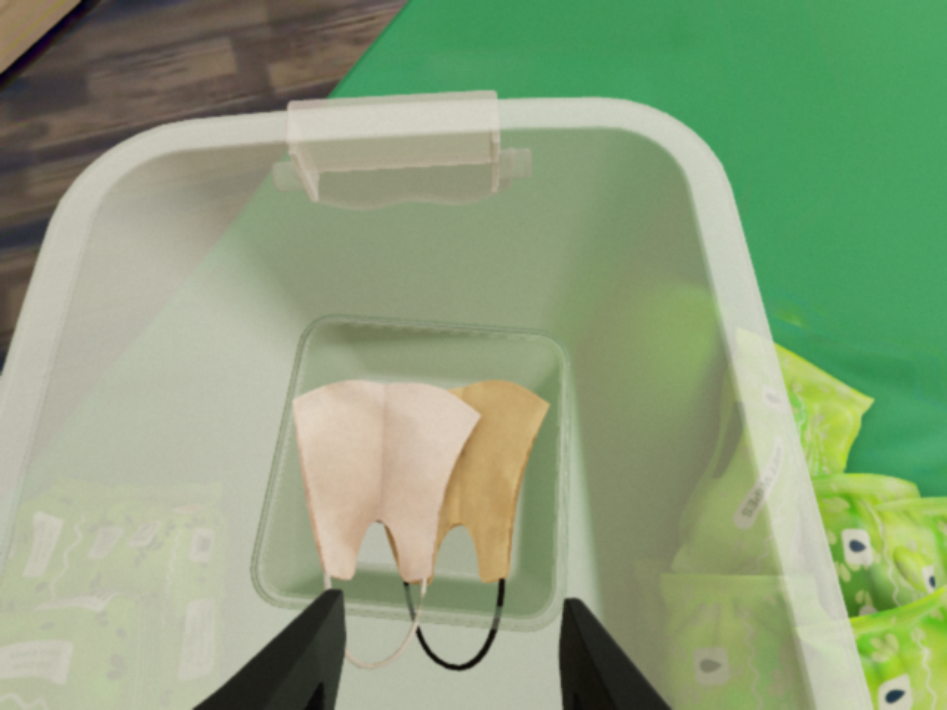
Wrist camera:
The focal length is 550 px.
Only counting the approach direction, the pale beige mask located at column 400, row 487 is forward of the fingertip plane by 7 in.
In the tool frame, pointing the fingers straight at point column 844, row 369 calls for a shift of 10 in right and 2 in down.
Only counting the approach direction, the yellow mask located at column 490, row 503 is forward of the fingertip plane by 7 in.
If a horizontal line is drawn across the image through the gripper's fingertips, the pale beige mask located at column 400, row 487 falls above it.
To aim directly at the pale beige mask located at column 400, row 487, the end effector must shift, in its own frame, down.
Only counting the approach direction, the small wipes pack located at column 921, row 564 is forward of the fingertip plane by 6 in.
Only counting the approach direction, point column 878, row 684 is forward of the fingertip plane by 3 in.
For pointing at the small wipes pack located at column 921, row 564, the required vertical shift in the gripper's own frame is down.
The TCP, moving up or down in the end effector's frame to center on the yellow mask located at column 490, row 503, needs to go 4 in down.
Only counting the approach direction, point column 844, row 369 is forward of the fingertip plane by 10 in.
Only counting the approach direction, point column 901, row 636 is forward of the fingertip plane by 4 in.
